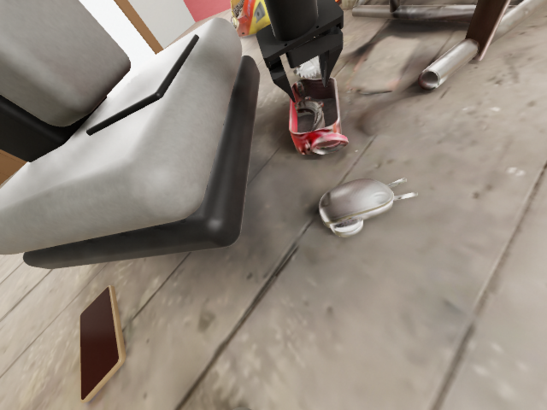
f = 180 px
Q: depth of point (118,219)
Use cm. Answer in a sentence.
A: Point (118,219) is at a depth of 19.3cm.
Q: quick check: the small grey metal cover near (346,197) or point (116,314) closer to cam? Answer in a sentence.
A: In this photo, of the small grey metal cover near (346,197) and point (116,314), the one closer to the camera is the small grey metal cover near (346,197).
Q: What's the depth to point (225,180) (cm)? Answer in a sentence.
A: The depth at point (225,180) is 24.7cm.
